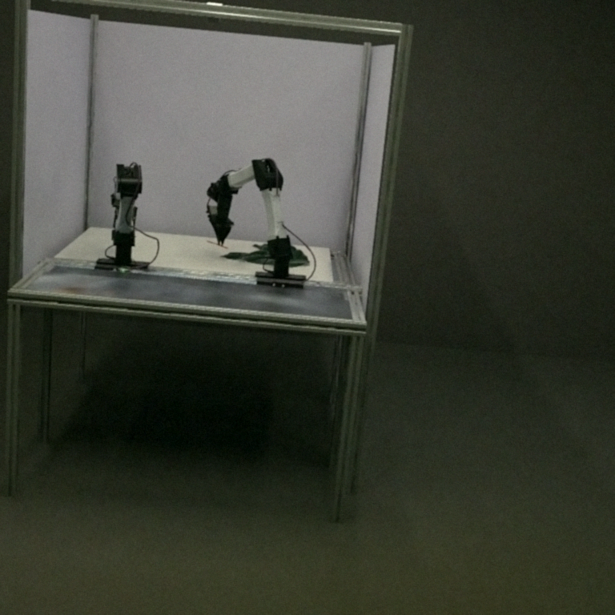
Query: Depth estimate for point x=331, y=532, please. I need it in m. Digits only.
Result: 3.50
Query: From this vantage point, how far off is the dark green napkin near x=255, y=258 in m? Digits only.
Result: 4.17
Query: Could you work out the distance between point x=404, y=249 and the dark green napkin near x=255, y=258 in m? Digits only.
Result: 1.80
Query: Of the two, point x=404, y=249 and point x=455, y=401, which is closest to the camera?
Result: point x=455, y=401
